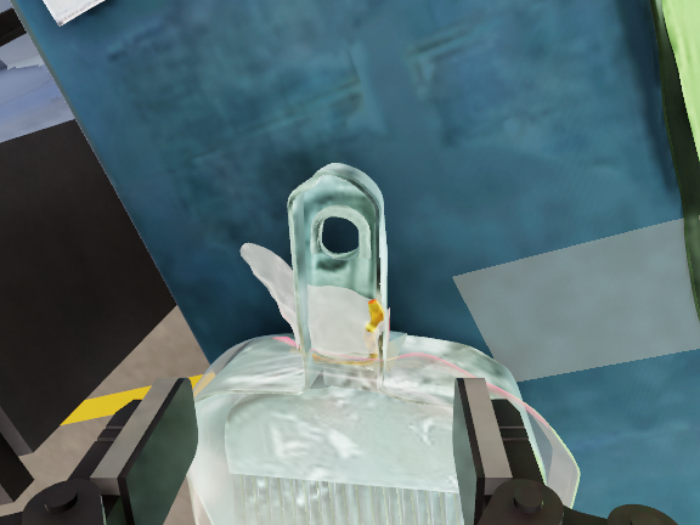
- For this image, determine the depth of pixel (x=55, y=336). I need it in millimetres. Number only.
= 342
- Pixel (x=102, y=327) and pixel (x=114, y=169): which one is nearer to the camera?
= pixel (x=114, y=169)
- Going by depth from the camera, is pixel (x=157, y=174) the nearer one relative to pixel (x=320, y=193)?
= no
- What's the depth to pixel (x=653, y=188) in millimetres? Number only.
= 198
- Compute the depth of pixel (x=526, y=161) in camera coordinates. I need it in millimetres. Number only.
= 202
